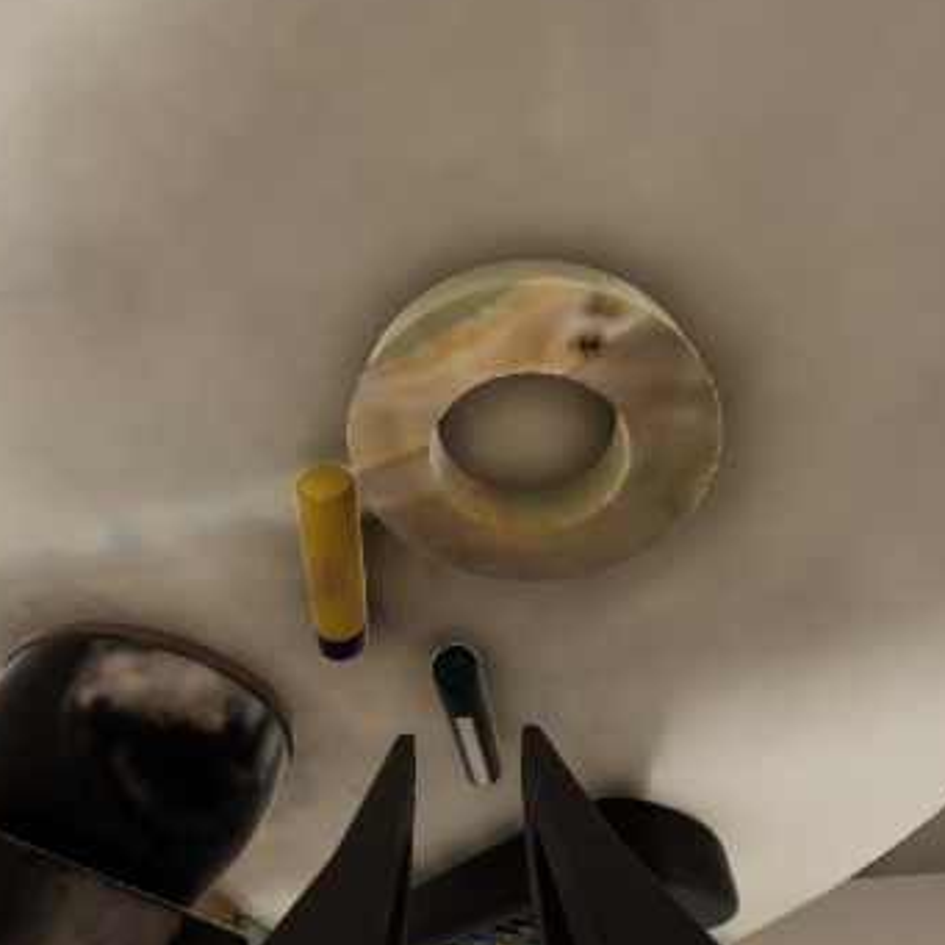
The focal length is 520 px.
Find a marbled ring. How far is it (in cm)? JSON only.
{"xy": [447, 514], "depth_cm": 7.8}
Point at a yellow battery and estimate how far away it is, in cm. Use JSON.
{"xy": [314, 489], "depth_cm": 8.0}
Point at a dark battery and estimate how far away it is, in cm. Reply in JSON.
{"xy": [450, 663], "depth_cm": 10.3}
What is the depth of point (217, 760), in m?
0.106
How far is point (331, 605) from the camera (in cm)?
9.0
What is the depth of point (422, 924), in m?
0.164
